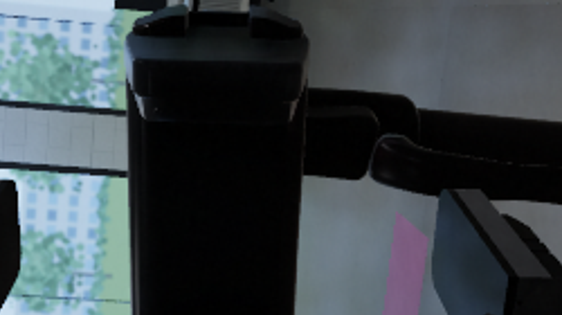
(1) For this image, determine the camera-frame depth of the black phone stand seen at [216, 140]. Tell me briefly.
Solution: Roughly 155 mm from the viewpoint.
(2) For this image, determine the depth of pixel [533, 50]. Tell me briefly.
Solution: Roughly 1846 mm from the viewpoint.
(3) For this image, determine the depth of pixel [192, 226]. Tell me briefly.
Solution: Roughly 161 mm from the viewpoint.
